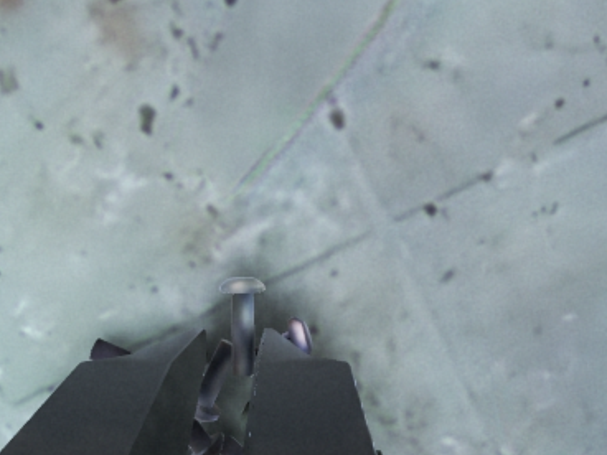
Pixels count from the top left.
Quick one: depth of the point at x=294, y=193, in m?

0.117 m

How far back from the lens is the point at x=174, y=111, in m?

0.113 m

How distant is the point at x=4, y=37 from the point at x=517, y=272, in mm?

120 mm

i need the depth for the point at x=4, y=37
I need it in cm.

10.9 cm

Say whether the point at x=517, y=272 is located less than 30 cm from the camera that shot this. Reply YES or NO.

YES

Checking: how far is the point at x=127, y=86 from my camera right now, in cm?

11.2 cm

